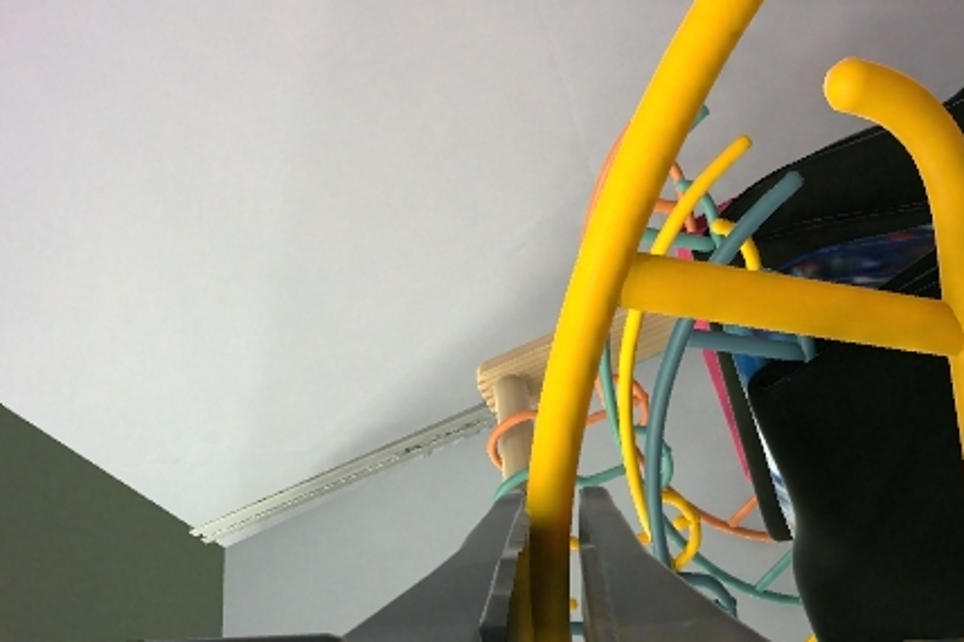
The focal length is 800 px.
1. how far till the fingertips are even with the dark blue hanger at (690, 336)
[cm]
14.2 centimetres
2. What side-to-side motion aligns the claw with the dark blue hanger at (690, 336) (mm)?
right by 54 millimetres
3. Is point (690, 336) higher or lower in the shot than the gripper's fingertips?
higher
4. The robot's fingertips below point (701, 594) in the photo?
no
